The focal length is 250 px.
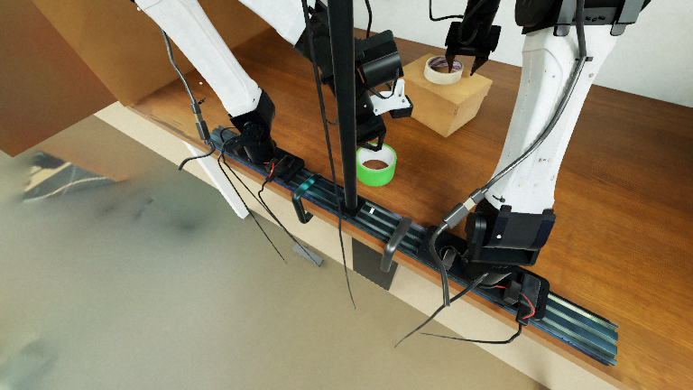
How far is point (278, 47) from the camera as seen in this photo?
0.982m

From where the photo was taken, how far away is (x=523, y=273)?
0.403 m

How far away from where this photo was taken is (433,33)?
916 millimetres

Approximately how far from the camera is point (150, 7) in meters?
0.328

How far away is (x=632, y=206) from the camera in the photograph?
520 millimetres

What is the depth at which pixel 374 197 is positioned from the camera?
21.86 inches

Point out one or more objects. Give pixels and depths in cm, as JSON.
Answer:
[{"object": "white tape roll", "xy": [433, 61], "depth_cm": 64.9}, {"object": "black cable", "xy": [316, 65], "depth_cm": 27.2}]

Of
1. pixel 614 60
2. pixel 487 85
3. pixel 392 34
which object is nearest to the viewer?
pixel 392 34

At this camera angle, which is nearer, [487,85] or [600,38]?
[600,38]

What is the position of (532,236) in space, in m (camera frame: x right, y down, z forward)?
(0.236, 0.053, 0.320)

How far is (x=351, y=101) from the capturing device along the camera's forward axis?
0.302m

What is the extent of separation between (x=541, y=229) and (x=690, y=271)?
38.9cm

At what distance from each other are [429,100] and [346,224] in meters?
0.375

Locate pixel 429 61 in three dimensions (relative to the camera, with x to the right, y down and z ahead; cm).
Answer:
(21.0, -33.5, 63.8)

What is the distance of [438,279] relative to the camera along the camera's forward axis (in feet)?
1.469

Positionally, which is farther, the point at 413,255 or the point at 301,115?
the point at 301,115

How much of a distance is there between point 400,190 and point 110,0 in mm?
906

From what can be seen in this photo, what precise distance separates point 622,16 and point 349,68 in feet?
0.806
